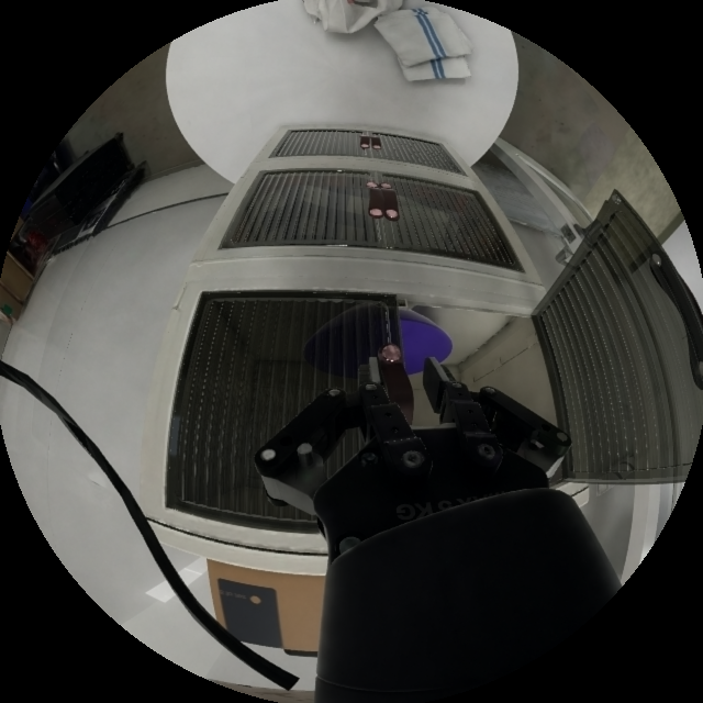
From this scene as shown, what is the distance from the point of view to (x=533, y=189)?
513 mm

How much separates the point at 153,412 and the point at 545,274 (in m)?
1.157

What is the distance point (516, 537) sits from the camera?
0.084 ft

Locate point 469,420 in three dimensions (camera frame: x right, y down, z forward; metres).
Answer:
(0.047, 0.027, 0.088)

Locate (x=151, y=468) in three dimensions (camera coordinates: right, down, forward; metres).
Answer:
(-0.168, 0.098, 0.142)

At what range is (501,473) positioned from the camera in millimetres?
67

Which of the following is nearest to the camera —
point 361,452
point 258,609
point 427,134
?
point 361,452

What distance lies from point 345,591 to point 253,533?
15.2 centimetres

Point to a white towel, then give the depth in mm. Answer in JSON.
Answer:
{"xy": [410, 78], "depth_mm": 299}

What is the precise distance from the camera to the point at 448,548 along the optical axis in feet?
0.095

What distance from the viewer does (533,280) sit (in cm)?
26.3

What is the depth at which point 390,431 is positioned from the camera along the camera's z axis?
0.084 meters

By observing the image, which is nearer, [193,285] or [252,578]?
[252,578]

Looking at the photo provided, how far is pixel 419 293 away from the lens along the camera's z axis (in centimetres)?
23.0

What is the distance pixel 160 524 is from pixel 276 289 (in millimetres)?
239

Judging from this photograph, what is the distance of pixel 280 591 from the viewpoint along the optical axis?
0.121 m

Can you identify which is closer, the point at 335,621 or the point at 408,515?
the point at 335,621

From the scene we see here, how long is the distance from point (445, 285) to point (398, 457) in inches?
8.46
